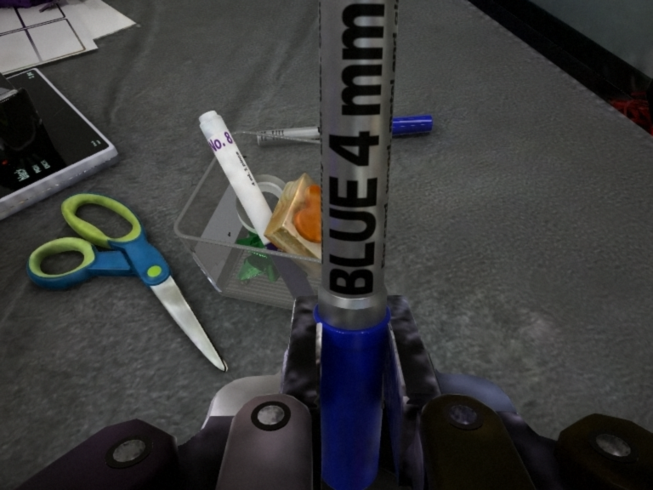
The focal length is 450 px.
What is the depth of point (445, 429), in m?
0.062
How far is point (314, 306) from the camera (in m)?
0.102
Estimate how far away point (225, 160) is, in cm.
28.5
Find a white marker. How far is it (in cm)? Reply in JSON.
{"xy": [223, 148], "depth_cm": 28.4}
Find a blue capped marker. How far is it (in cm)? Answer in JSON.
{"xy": [351, 61], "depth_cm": 7.2}
